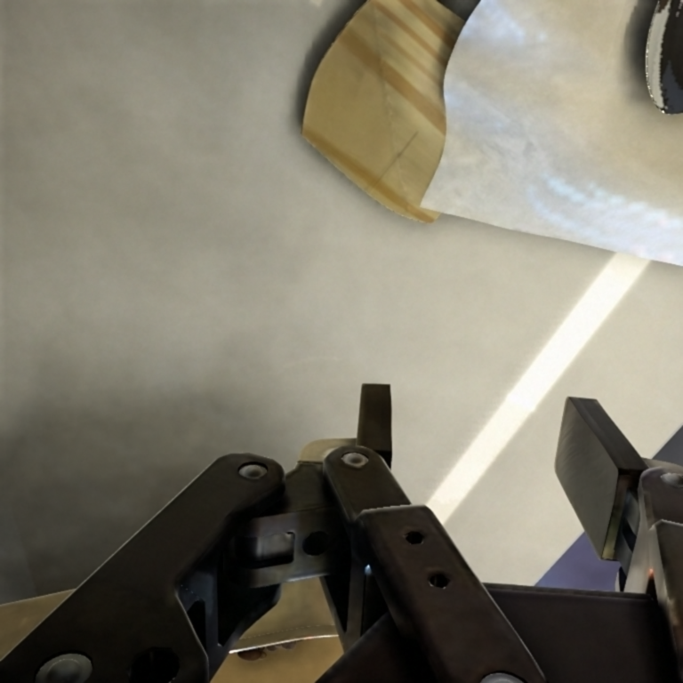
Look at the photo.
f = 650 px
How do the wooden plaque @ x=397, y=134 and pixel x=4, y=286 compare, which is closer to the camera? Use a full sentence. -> In this photo, of the wooden plaque @ x=397, y=134 and pixel x=4, y=286, the one closer to the camera is the wooden plaque @ x=397, y=134.
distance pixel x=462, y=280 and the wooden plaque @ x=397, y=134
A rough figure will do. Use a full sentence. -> Measured point to point, pixel x=462, y=280 and the wooden plaque @ x=397, y=134 are 7 centimetres apart.
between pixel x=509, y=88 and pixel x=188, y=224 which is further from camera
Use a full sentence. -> Ranking pixel x=509, y=88 and pixel x=188, y=224 by depth, the farther comes out as pixel x=188, y=224.
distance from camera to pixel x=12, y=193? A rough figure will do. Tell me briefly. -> The camera's distance to pixel x=12, y=193 comes out to 25 centimetres.
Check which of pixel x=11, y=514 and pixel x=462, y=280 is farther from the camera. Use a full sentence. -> Given pixel x=11, y=514 and pixel x=462, y=280, the farther one from the lens is pixel x=11, y=514.
